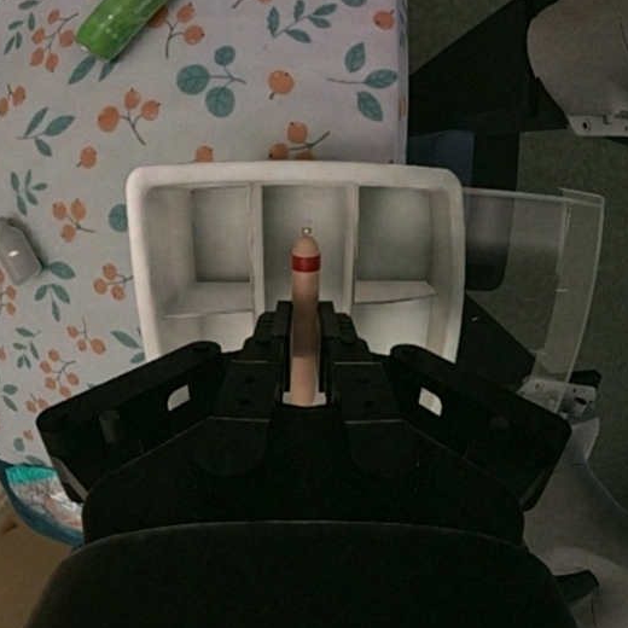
Q: How do the bottle at pixel 18,257 and pixel 412,361 compare, which is closer to the camera?
A) the bottle at pixel 18,257 B) pixel 412,361
A: B)
Q: How far is the bottle at pixel 18,257 to pixel 303,131?
A) 36.5 centimetres B) 56.3 centimetres
A: A)
Q: How do pixel 472,44 and pixel 303,131 compare, which is closer to the camera?
A) pixel 472,44 B) pixel 303,131
A: B)
Q: Which would the camera see as farther away: pixel 478,76 or pixel 548,21?
A) pixel 478,76 B) pixel 548,21
A: A)
Q: Depth to pixel 120,302, please.
A) 42.3 centimetres B) 69.1 centimetres
A: A)
